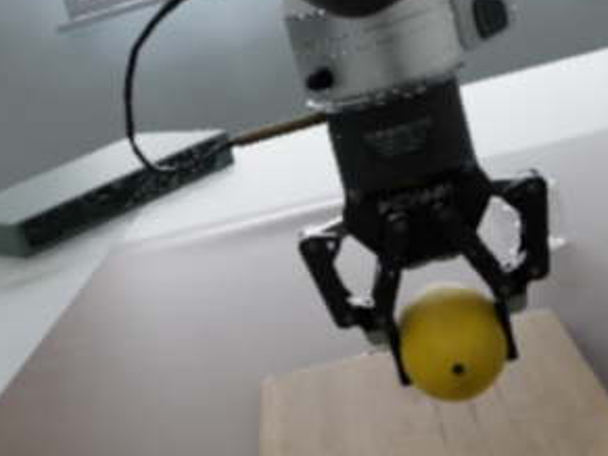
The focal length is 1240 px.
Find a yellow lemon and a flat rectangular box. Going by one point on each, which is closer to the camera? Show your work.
Yellow lemon: pixel (435, 337), depth ≈ 68.7 cm
Flat rectangular box: pixel (47, 212), depth ≈ 173.9 cm
Depths: 68.7 < 173.9
Answer: yellow lemon
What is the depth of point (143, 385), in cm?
113.4
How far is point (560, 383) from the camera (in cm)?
85.2
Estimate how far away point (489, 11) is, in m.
0.684
